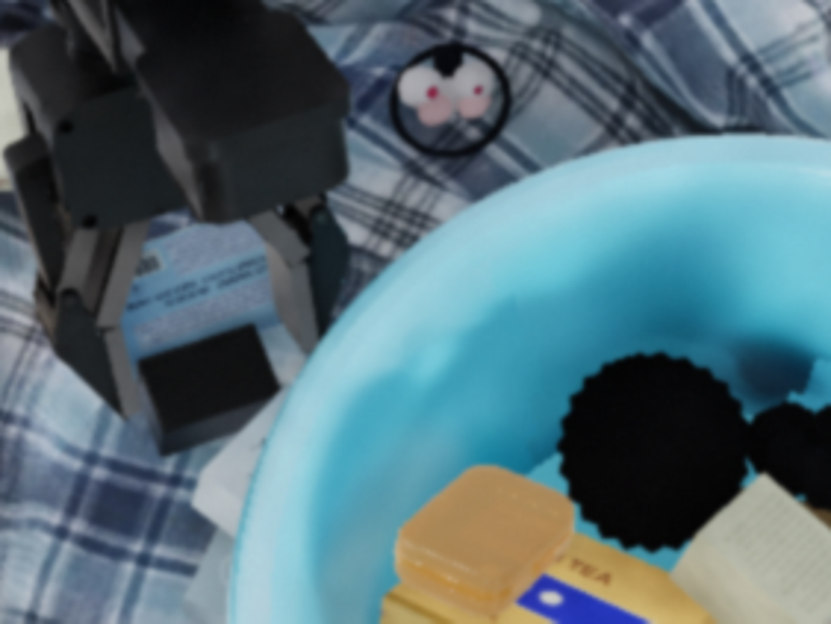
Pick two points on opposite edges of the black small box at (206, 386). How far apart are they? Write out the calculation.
Physical size ~ 3.7 cm
Opposite edges: (191, 341), (224, 435)
Size in the image = sqrt((224 - 191)**2 + (435 - 341)**2) = 100 px
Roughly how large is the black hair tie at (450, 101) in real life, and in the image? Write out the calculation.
Physical size ~ 4.9 cm
Opposite edges: (408, 144), (493, 59)
Size in the image = sqrt((493 - 408)**2 + (144 - 59)**2) = 120 px
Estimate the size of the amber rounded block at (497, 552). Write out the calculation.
Physical size ~ 4.3 cm
Opposite edges: (439, 494), (530, 585)
Size in the image = sqrt((530 - 439)**2 + (585 - 494)**2) = 129 px
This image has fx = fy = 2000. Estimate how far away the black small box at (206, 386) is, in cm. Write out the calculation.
Depth = focal length * physical size / size in the image = 2000 * 3.7 / 100 = 74.0 cm
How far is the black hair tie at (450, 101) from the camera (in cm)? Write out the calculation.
Depth = focal length * physical size / size in the image = 2000 * 4.9 / 120 = 81.7 cm
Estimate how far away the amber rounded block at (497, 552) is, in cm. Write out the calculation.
Depth = focal length * physical size / size in the image = 2000 * 4.3 / 129 = 66.7 cm
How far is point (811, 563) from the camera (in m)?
0.64
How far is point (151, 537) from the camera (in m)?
0.69
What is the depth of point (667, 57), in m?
0.71
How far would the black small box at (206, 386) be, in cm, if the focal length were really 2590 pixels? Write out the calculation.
Depth = focal length * physical size / size in the image = 2590 * 3.7 / 100 = 95.8 cm
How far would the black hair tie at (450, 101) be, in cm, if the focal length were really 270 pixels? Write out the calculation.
Depth = focal length * physical size / size in the image = 270 * 4.9 / 120 = 11.0 cm
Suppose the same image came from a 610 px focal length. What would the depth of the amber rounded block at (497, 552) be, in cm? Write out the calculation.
Depth = focal length * physical size / size in the image = 610 * 4.3 / 129 = 20.3 cm
